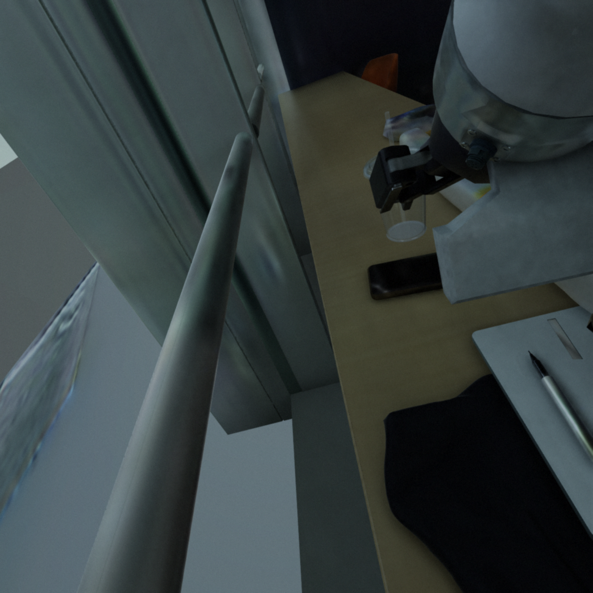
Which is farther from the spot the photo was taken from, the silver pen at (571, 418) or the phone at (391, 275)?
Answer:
the phone
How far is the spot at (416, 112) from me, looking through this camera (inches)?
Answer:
approximately 41.9 inches
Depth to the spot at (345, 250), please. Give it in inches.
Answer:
approximately 24.5 inches
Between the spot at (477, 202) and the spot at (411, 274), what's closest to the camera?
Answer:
the spot at (477, 202)
